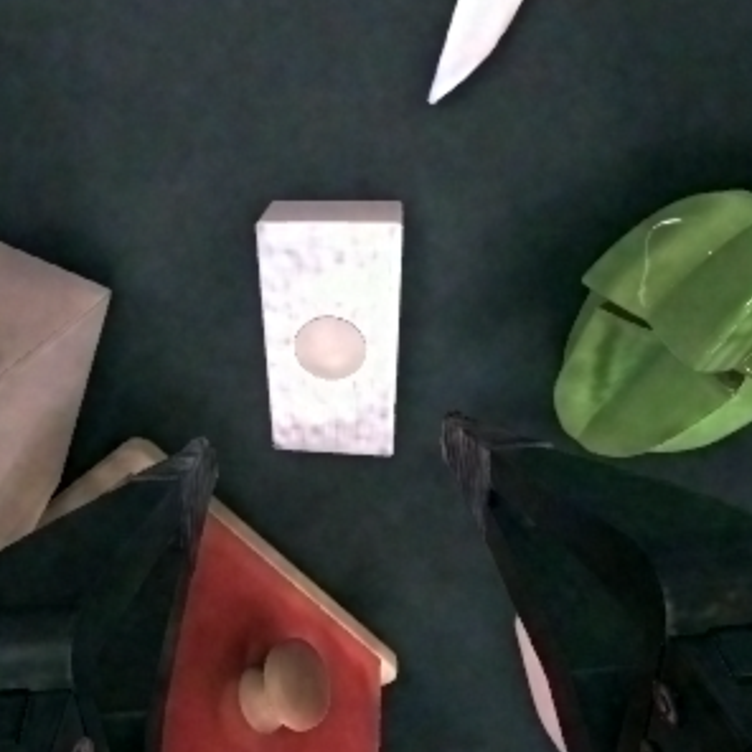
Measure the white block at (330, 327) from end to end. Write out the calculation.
Real span: about 7.3 cm
Edges: (330, 200), (330, 452)
Span in the image = 452 - 200 = 252 px
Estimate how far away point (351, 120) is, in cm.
14.5
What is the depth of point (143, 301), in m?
0.18
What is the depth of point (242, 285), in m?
0.17
